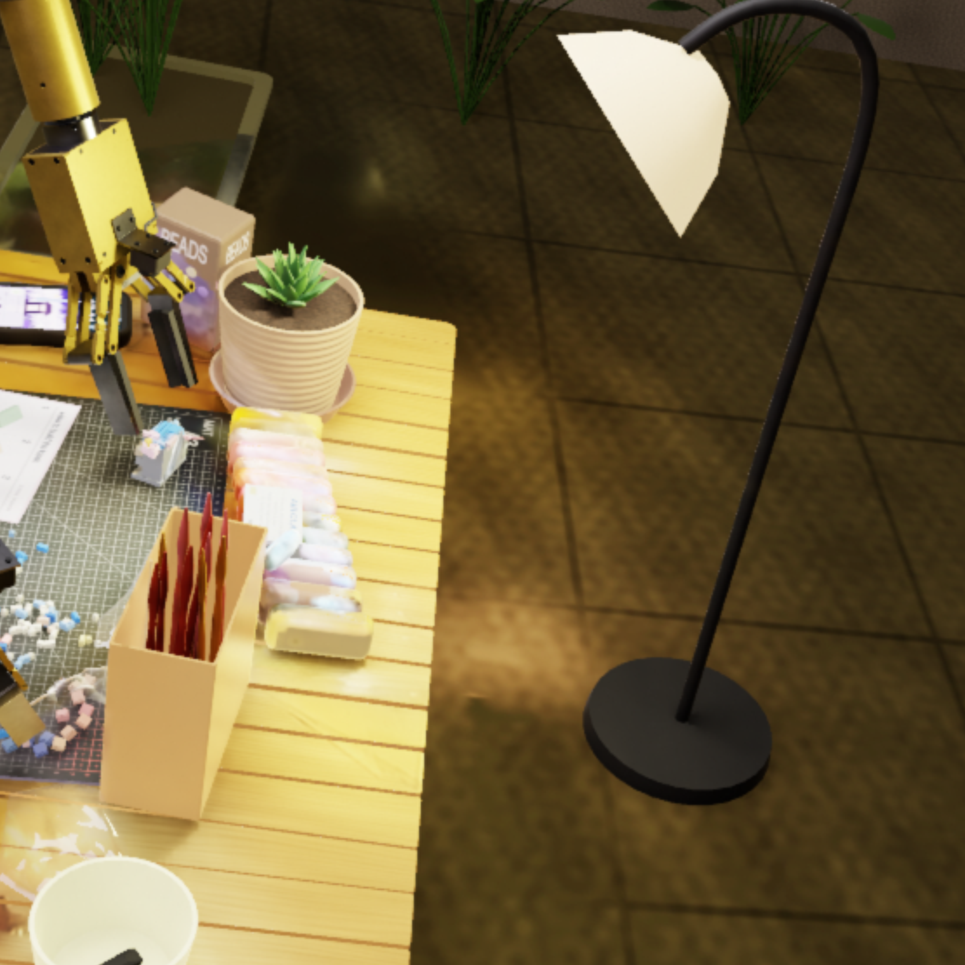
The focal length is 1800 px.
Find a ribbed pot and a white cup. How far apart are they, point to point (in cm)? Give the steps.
Ribbed pot: pixel (259, 319), depth ≈ 153.5 cm
White cup: pixel (75, 925), depth ≈ 109.3 cm
Difference in the image plane ≈ 40.3 cm
Depth difference = 153.5 - 109.3 = 44.2 cm
Straight-line distance = sqrt(difference in the image plane^2 + depth difference^2) = sqrt(40.3^2 + 44.2^2) = 59.8 cm
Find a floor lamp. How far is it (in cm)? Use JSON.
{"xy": [677, 150], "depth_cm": 128.4}
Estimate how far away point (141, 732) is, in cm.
115.6
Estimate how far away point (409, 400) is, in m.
1.66
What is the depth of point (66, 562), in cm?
138.1
